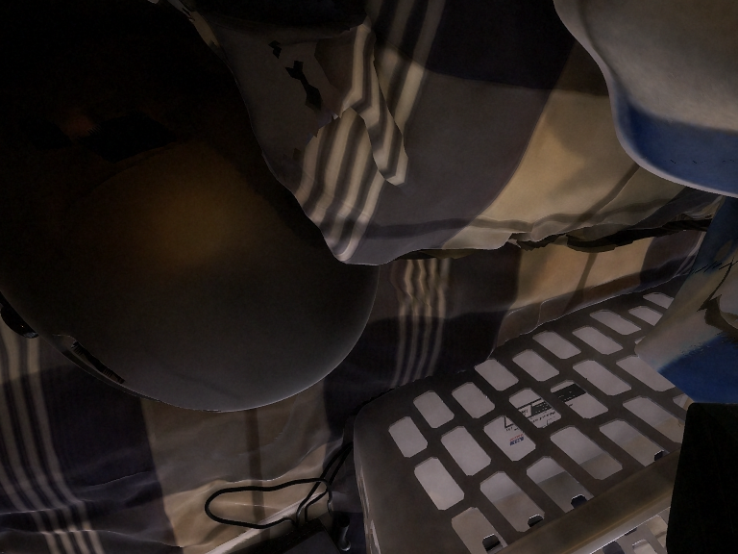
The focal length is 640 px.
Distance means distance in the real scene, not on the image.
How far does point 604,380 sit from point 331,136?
0.611 meters

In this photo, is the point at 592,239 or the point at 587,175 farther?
the point at 592,239

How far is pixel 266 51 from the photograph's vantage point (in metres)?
0.217

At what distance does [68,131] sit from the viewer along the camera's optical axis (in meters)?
0.284

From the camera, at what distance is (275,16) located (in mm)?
223

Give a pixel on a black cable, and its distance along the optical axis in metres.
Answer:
(250,525), 0.604 metres

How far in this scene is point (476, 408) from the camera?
26.94 inches

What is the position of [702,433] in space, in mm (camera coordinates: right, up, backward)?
(36, -17, -69)

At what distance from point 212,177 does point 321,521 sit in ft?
1.700

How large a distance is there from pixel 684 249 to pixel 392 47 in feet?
1.568

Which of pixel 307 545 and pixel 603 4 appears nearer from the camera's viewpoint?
pixel 603 4

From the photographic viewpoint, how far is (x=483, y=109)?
0.259 meters

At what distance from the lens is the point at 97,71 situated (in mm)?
290

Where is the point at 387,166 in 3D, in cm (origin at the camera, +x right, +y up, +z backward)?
(0.8, 4.4, -25.6)

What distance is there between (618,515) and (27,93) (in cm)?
39.3

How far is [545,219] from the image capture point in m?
0.340

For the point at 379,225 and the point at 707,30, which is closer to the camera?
the point at 707,30

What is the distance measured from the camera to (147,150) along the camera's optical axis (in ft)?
0.935
